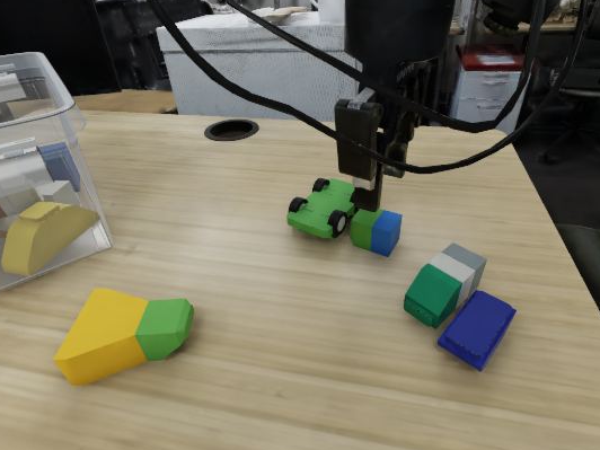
The camera sees the green toy car seen at (326, 195) at a depth of 16.4 inches.
The distance from the dark blue toy block seen at (464, 342) to the surface at (360, 47) is 8.5 inches.
From the lens, the surface at (572, 327) is about 11.3 inches away.
Of the surface at (138, 218) and the dark blue toy block seen at (464, 342), nearest the camera position is the dark blue toy block seen at (464, 342).
The estimated depth of the surface at (113, 221) from the camera is 17.3 inches.
In this image, the depth of the surface at (397, 435) is roughly 9.2 inches.
The depth of the surface at (311, 376) is 10.6 inches.
From the viewpoint of this photo, the surface at (360, 47) is 9.7 inches away.
